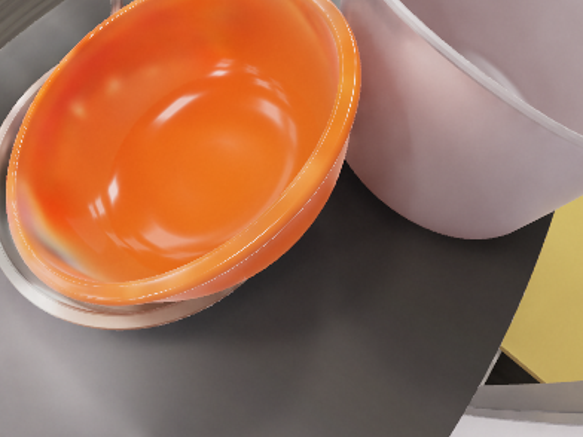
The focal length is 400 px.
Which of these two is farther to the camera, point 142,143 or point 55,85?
point 142,143

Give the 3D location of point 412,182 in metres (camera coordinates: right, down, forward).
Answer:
(0.040, -0.012, 0.128)

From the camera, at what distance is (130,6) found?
124 mm

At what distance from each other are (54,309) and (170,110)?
0.09 metres

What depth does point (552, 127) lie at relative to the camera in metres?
0.08

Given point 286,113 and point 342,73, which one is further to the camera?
point 286,113

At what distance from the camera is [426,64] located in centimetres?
8.8

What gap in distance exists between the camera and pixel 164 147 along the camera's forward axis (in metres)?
0.15

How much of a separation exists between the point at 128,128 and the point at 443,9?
16.4 cm

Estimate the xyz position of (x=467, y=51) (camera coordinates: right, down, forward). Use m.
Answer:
(0.098, -0.093, 0.193)

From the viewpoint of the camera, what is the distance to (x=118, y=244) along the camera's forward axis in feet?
0.42

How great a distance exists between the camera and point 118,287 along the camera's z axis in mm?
79

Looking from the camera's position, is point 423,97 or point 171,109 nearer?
point 423,97

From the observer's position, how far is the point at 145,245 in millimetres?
130

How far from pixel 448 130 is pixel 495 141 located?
0.01 metres

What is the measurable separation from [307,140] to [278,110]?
1.9 cm

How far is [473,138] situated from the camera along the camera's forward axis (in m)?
0.09
